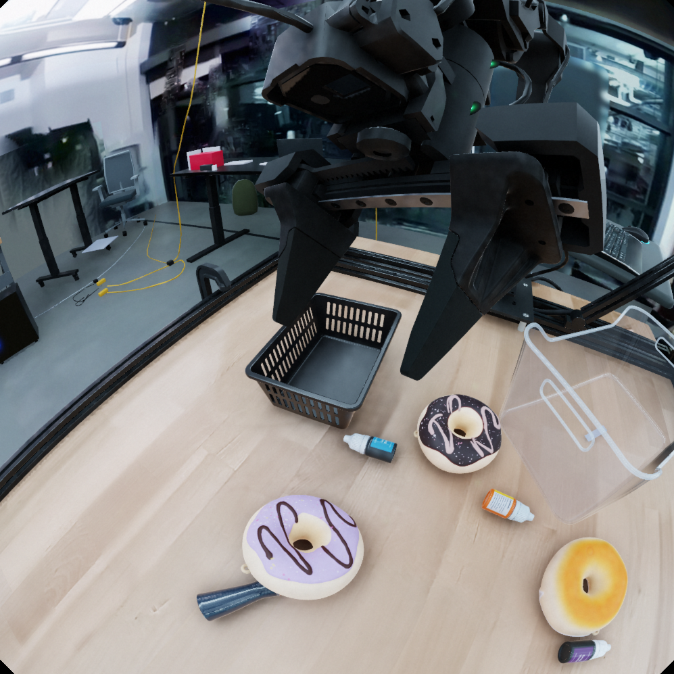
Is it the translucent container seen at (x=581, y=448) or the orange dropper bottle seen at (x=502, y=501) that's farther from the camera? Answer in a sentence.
Of the translucent container seen at (x=581, y=448) and the orange dropper bottle seen at (x=502, y=501), the one sitting further away is the orange dropper bottle.

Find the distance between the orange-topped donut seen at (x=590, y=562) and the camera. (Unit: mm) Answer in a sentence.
The estimated depth of the orange-topped donut seen at (x=590, y=562) from the camera is 147 millimetres.

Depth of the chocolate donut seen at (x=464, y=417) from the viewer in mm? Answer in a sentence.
From the viewpoint of this photo, the chocolate donut seen at (x=464, y=417) is 276 millimetres away.

